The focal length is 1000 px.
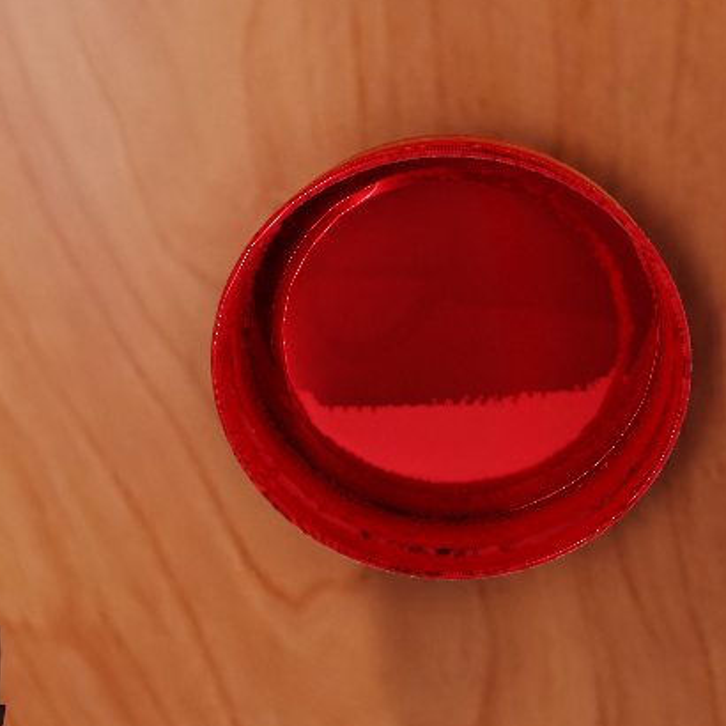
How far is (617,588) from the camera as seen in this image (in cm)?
16.4

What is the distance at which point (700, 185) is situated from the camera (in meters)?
0.135

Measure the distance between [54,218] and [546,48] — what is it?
73 mm

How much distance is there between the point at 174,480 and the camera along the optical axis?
16.3 centimetres

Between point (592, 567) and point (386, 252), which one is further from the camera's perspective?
point (592, 567)

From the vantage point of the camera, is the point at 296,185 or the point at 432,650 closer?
the point at 296,185

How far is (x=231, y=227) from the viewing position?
0.144 m

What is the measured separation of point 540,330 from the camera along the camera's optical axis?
14.5 cm

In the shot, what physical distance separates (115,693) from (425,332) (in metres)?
0.091

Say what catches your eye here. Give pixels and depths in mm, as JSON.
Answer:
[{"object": "red round lid", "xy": [471, 383], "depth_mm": 150}]

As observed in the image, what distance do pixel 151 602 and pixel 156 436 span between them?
3.3 cm

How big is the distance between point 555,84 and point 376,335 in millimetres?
44

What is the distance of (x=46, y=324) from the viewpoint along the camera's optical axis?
6.05 inches

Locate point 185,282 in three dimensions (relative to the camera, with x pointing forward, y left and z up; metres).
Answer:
(0.148, 0.026, 0.012)

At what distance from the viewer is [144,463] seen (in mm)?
162

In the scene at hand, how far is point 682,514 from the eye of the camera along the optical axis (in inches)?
6.18

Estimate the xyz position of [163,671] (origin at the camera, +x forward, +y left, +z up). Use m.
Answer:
(0.180, 0.035, -0.055)
